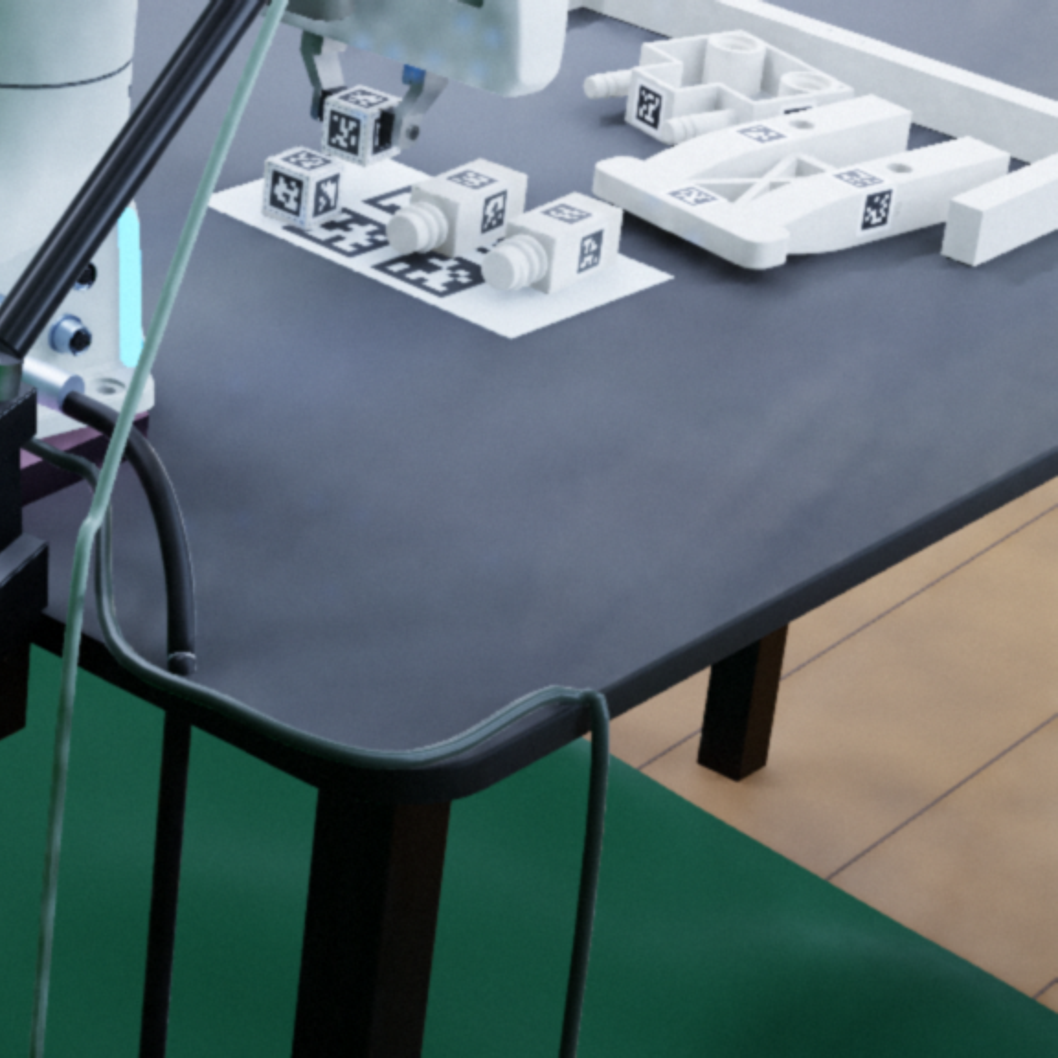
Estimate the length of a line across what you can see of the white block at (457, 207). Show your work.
Real span ~ 4.3 cm
Edge pixels: (443, 172), (474, 249)
Span in pixels = sqrt((474 - 443)**2 + (249 - 172)**2) = 83 px
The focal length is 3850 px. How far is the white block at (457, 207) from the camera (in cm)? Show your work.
Depth = focal length * real span / span in pixels = 3850 * 4.3 / 83 = 199.5 cm
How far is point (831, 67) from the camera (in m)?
2.17
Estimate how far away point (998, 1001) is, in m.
2.69
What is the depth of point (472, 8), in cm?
189.0
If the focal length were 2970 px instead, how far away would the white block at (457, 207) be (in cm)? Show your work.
Depth = focal length * real span / span in pixels = 2970 * 4.3 / 83 = 153.9 cm
